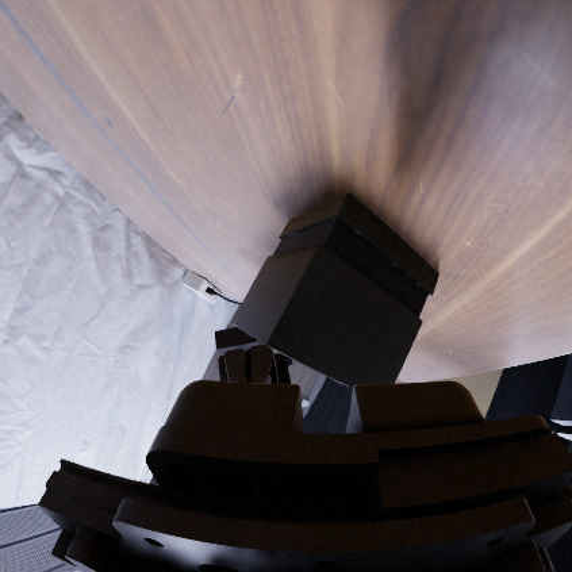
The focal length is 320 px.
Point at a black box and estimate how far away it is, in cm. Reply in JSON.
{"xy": [330, 318], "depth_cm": 17.1}
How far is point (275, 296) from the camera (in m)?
0.18
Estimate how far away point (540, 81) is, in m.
0.07
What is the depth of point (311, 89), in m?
0.12
